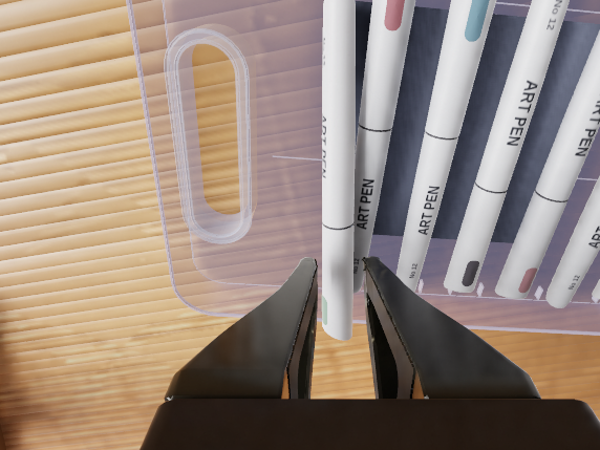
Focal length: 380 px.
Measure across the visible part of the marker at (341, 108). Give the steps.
True span: about 1.1 cm
Edge pixels: (322, 108), (355, 108)
Span in the image = 355 - 322 = 33 px
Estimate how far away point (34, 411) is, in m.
0.23
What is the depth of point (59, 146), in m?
0.15
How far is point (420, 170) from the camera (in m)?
0.14
